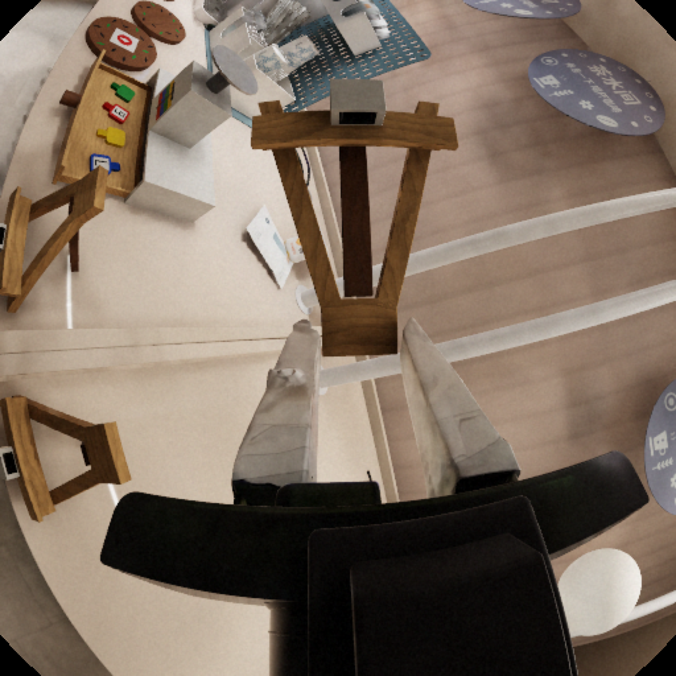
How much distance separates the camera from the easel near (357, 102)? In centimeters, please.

8.8 centimeters.

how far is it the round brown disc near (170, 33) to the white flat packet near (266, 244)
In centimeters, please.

47.8 centimeters.

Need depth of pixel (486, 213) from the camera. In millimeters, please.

599 millimeters.

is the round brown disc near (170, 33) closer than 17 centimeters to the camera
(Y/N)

N.

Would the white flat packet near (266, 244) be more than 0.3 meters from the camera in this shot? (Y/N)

Y.

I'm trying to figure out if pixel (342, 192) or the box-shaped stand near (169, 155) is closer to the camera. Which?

Pixel (342, 192).

